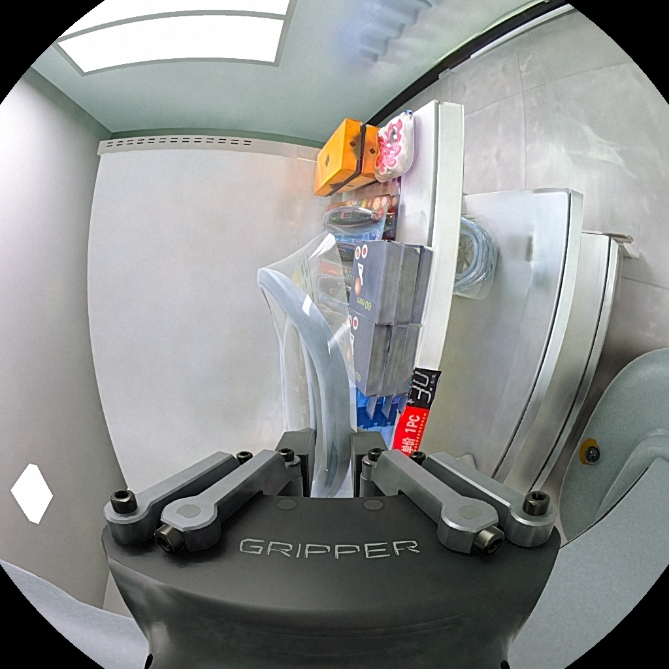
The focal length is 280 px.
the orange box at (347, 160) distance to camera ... 13.3 inches
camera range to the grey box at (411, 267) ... 10.3 inches
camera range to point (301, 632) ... 0.8 inches
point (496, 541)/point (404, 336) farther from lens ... Point (404, 336)
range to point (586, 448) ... 15.9 inches
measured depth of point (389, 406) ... 12.3 inches
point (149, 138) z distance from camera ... 14.7 inches
